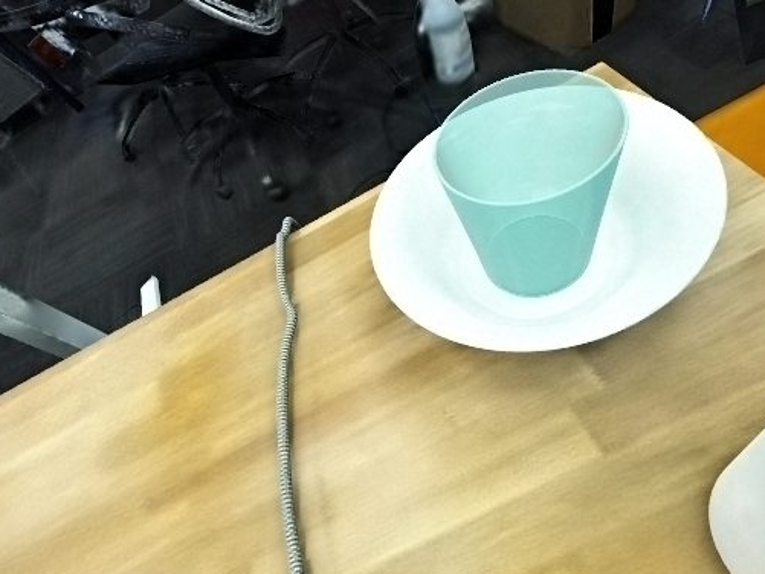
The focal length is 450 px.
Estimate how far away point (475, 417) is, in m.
0.23
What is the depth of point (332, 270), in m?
0.30
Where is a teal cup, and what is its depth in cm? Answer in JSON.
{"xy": [550, 124], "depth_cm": 21.2}
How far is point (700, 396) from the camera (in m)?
0.20
